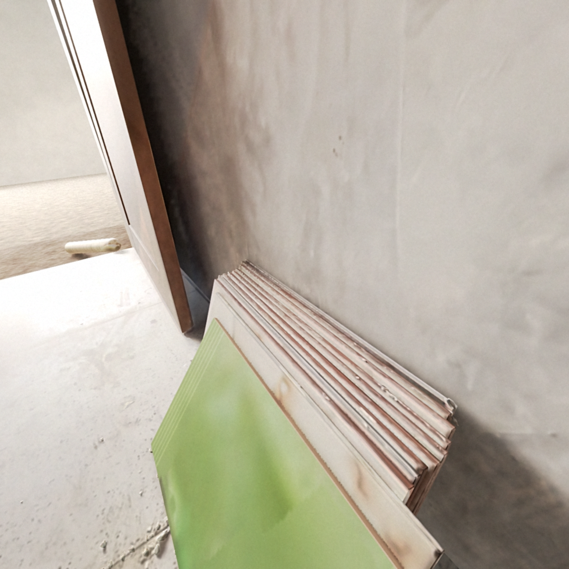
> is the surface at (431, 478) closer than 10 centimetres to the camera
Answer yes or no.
No.
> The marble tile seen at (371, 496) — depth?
21.9 centimetres.
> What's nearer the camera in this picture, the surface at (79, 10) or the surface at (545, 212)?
The surface at (545, 212).
